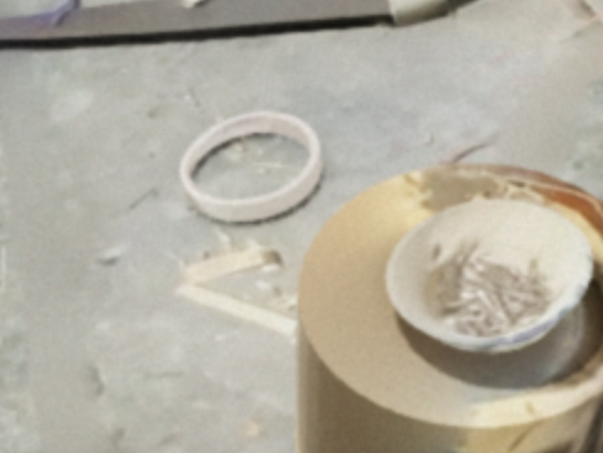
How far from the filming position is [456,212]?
748mm

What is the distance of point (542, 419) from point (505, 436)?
1.6 cm

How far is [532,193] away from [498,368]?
0.102 m

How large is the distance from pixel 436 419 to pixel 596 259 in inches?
4.33

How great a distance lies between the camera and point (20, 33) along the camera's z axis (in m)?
1.272

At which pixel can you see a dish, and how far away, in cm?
(481,289), 72.9 cm

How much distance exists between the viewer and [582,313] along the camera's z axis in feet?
2.364

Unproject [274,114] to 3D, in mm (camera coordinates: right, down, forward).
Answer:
(-18, -73, 1147)

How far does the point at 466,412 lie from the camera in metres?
0.686

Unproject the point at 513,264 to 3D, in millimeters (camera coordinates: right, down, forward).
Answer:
(88, 16, 737)

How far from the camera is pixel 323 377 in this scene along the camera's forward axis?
713mm

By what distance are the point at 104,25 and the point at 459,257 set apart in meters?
0.579

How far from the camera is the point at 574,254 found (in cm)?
72.2

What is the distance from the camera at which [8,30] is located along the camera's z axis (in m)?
1.277

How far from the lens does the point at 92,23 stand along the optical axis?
1.266 metres
